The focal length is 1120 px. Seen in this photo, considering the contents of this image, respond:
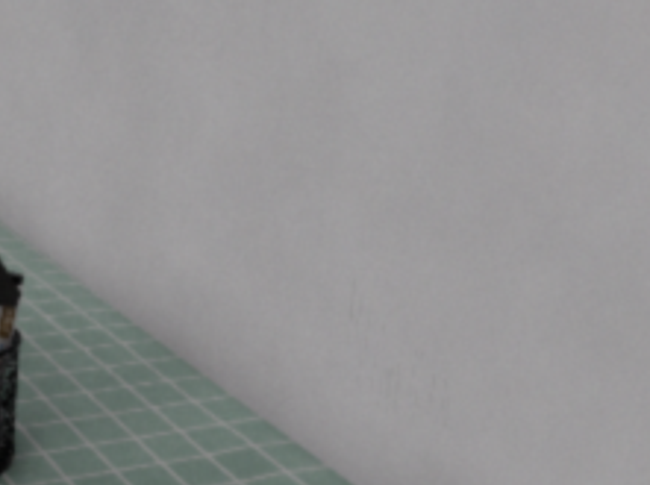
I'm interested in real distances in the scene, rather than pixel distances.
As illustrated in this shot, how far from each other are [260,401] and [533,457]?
302 millimetres

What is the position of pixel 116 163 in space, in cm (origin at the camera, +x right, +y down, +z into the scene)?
(-21.1, -8.1, 112.8)

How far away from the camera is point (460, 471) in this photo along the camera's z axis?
0.74m

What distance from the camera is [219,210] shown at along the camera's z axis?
965 mm

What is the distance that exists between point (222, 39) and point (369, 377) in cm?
32.0

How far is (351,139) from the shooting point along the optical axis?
808mm

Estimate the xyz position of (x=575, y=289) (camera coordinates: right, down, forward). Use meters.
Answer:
(0.136, 0.027, 0.651)

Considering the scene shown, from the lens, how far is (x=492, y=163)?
2.287 ft

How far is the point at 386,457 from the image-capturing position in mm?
797

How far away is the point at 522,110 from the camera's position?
2.217ft

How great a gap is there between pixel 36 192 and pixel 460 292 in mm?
734

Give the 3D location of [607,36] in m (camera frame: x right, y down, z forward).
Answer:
(0.145, -0.107, 0.624)

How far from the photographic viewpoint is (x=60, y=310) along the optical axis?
1.12m

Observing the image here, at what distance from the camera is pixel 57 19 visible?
1228 mm

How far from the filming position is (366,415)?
0.81 meters
